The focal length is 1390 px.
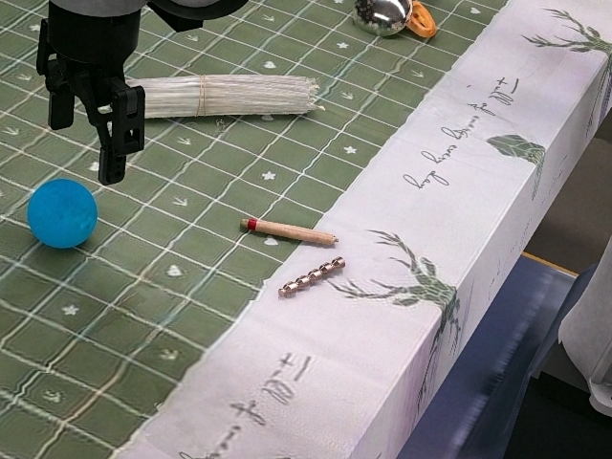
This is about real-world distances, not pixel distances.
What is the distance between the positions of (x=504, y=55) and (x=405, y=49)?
0.124 meters

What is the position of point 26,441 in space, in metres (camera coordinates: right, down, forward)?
(-0.219, 0.166, 1.091)

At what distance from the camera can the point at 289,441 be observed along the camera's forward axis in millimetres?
1133

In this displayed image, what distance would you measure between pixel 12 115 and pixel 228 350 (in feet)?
1.312

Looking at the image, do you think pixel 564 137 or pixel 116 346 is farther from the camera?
pixel 564 137

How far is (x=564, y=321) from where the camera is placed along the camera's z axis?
4.154ft

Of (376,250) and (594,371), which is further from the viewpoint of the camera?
(376,250)

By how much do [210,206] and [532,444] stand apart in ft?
1.258

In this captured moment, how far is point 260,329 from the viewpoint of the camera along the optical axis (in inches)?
48.66

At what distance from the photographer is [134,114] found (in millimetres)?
1146

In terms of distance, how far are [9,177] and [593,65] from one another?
0.746 meters

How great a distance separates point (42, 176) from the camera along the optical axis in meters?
1.364

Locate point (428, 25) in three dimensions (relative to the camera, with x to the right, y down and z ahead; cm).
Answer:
(15.0, -24.9, 169.7)

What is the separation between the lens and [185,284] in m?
1.269

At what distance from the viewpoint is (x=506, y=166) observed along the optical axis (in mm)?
1501

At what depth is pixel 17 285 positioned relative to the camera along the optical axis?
123.6 cm

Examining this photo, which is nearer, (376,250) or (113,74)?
(113,74)
